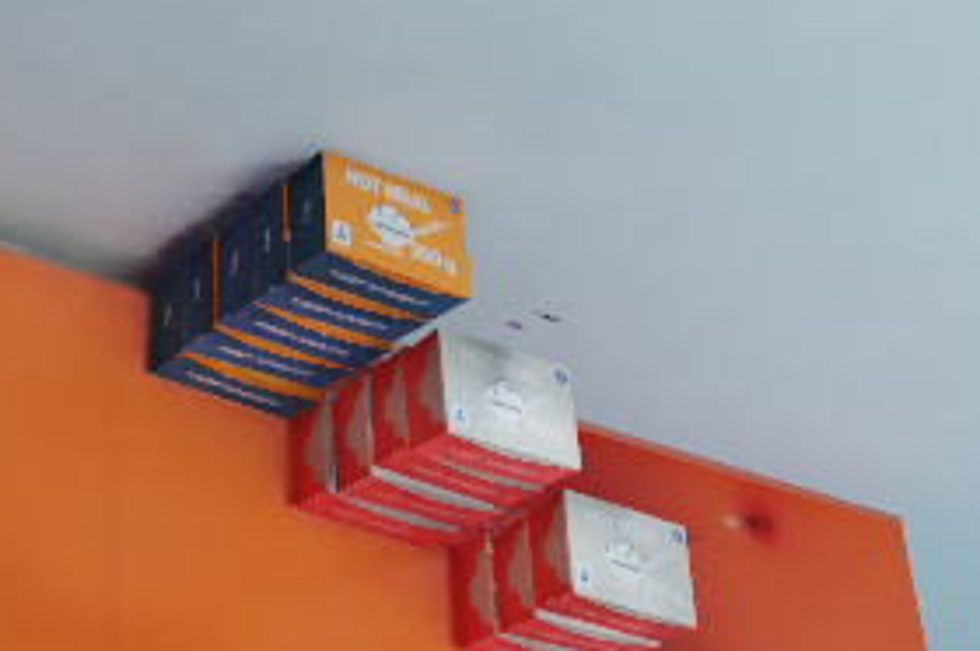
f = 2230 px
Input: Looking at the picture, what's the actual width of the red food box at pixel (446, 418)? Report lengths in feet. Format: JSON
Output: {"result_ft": 0.4}
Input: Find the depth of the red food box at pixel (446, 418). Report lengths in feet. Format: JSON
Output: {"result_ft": 7.0}
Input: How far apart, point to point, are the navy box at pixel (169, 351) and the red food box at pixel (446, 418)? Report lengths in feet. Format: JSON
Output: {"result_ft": 1.0}
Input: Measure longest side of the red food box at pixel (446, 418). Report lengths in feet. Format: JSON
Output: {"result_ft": 0.6}
